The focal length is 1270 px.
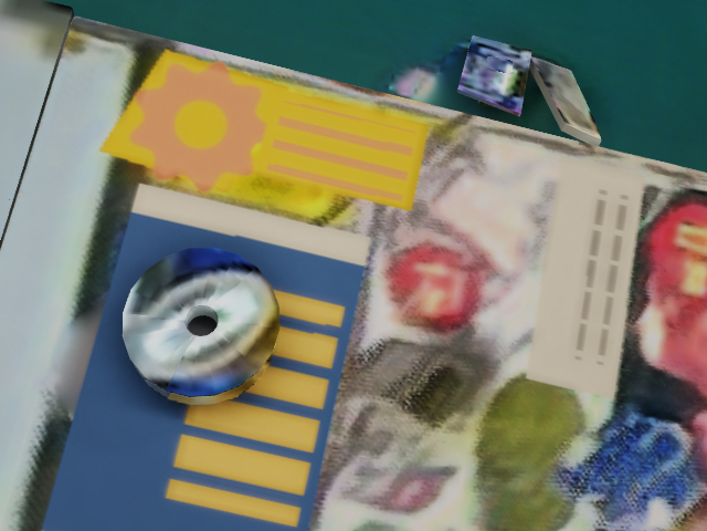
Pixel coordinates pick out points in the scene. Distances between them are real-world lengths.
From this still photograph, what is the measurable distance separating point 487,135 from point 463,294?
46 millimetres

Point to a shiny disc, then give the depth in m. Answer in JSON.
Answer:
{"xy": [189, 295], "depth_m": 0.312}

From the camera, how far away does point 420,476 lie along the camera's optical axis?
32.0cm

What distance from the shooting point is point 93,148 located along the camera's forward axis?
33.6cm

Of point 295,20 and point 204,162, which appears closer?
point 204,162

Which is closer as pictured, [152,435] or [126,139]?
[152,435]

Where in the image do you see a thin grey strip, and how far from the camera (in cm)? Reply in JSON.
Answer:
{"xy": [557, 77], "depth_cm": 37.7}

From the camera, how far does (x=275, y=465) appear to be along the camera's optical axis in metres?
0.317

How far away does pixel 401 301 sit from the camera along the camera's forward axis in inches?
13.10

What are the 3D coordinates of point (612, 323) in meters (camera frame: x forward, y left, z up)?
(0.338, -0.069, -0.015)

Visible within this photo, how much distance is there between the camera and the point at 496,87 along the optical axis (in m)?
0.366

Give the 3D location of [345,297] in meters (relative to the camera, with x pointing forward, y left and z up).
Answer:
(0.331, 0.002, -0.008)

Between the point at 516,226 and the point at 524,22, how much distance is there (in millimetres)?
79

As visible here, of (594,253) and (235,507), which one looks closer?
(235,507)

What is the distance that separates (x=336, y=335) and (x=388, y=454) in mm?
33

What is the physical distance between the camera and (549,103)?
1.189 feet

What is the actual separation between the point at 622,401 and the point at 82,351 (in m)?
0.140

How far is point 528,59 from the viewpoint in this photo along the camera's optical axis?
14.92 inches

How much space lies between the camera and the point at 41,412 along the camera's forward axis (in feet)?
1.031
